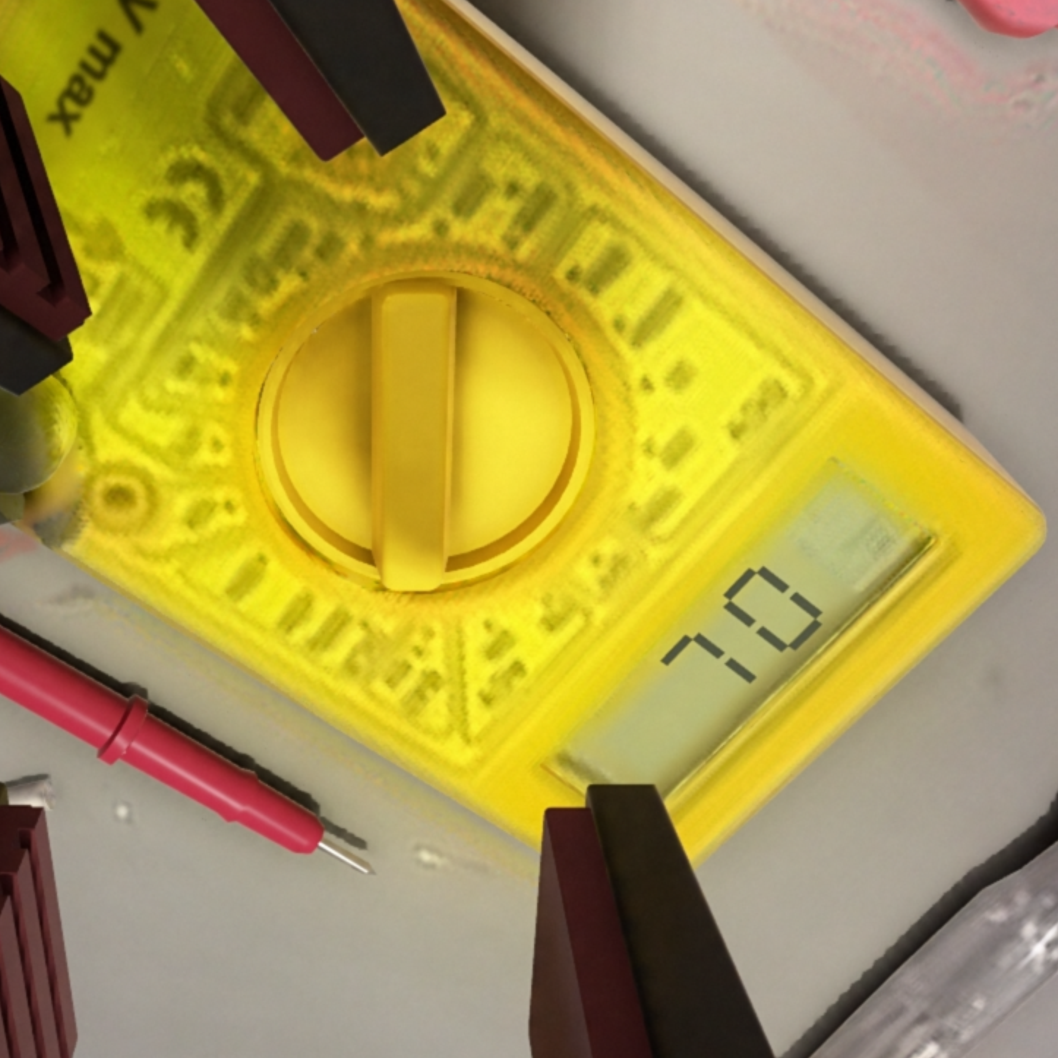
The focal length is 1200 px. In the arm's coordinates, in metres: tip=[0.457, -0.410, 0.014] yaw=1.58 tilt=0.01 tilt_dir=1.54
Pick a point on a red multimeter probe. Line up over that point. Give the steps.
Red multimeter probe: pixel (35, 668)
Where the gripper would land: (325, 543)
Offset right in the picture ≈ -0.040 m
Offset up in the picture ≈ -0.025 m
Picture right, in the arm's axes = (cos(yaw), sin(yaw)) = (cos(1.58), sin(1.58)) = (-0.009, 1.000)
Picture up, in the arm's axes = (-sin(yaw), cos(yaw)) = (-1.000, -0.009)
Move = offset right × picture right + offset up × picture up = -0.040 × (-0.009, 1.000) + (-0.025) × (-1.000, -0.009) = (0.025, -0.040) m
Goal = tip + move = (0.457, -0.410) + (0.025, -0.040) = (0.482, -0.450) m
Distance to move = √(0.025² + (-0.040)²) = 0.047 m
Lined up to begin with (within 0.02 m)? 0.047 ≥ 0.02, so no
